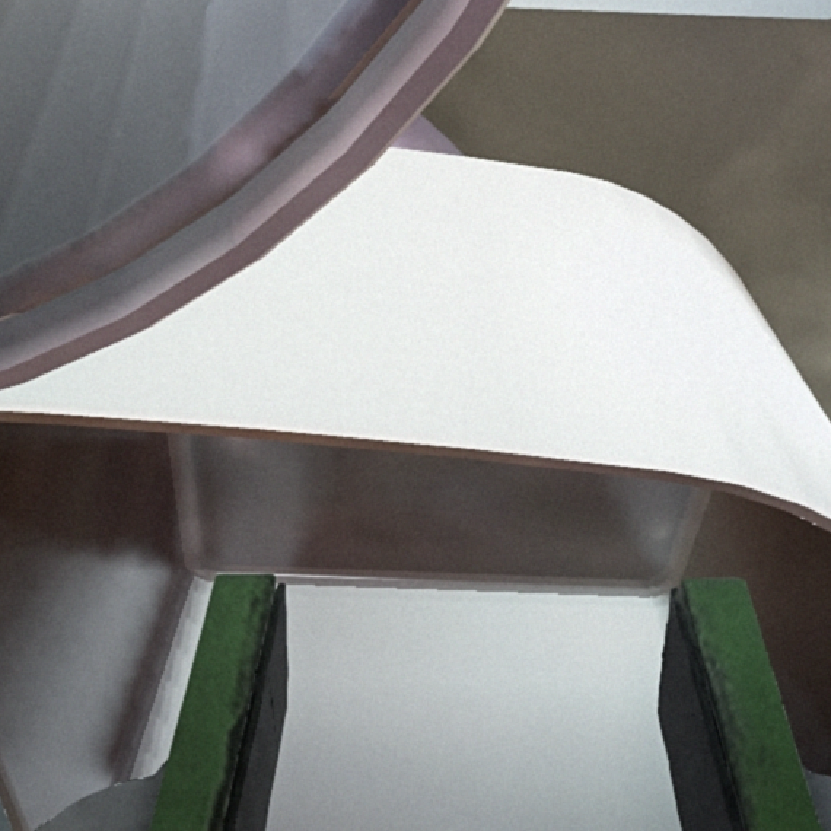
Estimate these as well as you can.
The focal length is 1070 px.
Gripper needs to go left or right to reach the spot at pixel (x=557, y=515)? right
I need the approach-axis distance from the fingertips to the spot at pixel (x=528, y=646). Report lengths in metres. No need to be exact. 0.03 m
In which lateral direction, left or right, does the spot at pixel (x=751, y=3) sit relative to the gripper? right
Aligning with the spot at pixel (x=528, y=646). Lateral correction? Vertical correction, in metres? No need to be exact. right: 0.01 m and down: 0.03 m
